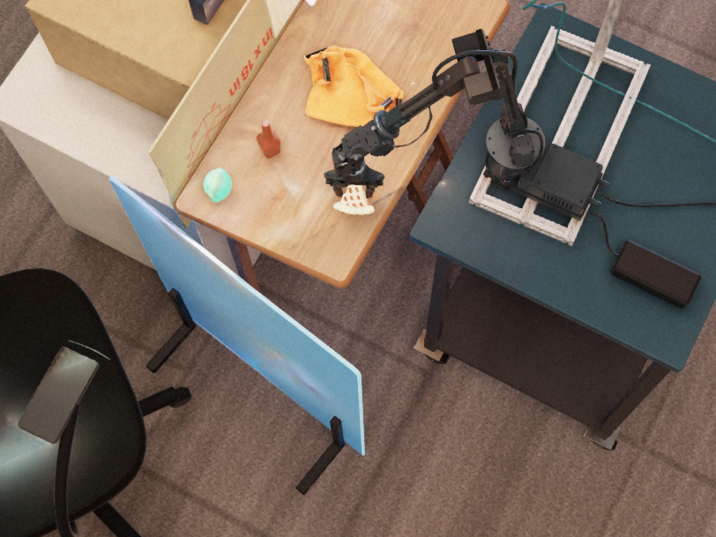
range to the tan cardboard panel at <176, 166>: 206 cm
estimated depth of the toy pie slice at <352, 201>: 206 cm
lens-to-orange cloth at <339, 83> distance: 216 cm
